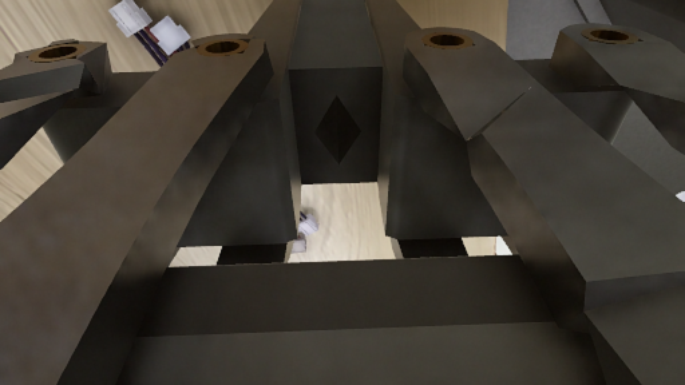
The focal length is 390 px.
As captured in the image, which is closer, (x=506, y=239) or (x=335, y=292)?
(x=335, y=292)

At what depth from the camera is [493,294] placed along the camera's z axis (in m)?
0.024

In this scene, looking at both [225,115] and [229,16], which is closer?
[225,115]

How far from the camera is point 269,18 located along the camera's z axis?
0.072 m

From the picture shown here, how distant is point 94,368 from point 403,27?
0.211 feet

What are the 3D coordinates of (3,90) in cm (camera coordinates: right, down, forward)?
(-3.5, -1.1, 4.0)

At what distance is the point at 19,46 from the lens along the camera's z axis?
0.456 feet

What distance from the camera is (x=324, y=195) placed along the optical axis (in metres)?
0.187

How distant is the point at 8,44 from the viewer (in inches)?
5.45

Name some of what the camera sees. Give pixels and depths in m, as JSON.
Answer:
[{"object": "wire assembly", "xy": [139, 22], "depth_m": 0.130}]

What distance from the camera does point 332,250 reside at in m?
0.212

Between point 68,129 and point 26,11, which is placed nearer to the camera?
point 68,129

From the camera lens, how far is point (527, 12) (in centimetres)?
43.3

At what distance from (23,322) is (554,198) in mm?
28

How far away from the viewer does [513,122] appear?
0.030 m

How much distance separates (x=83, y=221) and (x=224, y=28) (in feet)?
0.434

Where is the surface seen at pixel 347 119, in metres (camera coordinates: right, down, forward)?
(0.001, -0.014, 0.072)

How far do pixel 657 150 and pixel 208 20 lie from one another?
0.657 metres
